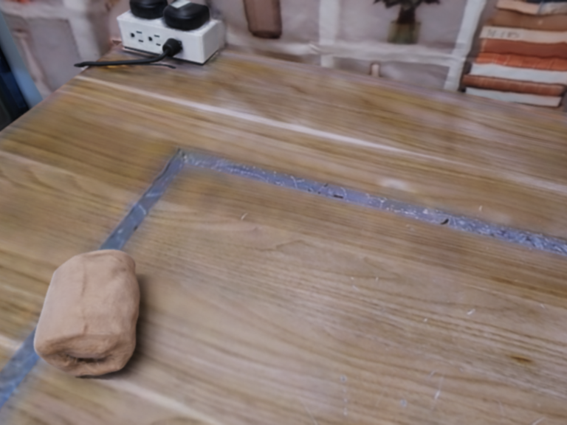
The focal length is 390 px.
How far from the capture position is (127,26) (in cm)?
58.5

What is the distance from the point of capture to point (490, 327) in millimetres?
330

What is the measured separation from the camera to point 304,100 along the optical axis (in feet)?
1.790

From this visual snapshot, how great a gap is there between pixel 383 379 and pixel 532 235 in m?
0.233

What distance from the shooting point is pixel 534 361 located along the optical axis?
0.312 metres

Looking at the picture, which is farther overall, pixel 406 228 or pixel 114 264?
pixel 406 228

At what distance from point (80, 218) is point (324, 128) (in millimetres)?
301

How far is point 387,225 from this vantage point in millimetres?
400

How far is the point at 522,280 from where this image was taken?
36.4 centimetres

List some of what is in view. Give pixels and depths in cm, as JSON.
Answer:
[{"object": "white power socket box", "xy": [183, 33], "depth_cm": 56.5}]

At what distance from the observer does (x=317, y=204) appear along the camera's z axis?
414 mm

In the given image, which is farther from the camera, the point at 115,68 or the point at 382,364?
the point at 115,68

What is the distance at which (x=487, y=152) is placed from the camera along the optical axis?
0.490 m

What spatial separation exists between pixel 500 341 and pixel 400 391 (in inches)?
3.95

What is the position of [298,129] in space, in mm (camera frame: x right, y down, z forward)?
(19, -106, 500)

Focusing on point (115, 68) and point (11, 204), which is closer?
point (11, 204)

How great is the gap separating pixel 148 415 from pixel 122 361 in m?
0.041

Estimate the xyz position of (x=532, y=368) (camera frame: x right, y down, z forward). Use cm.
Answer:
(19.6, 12.2, 30.9)
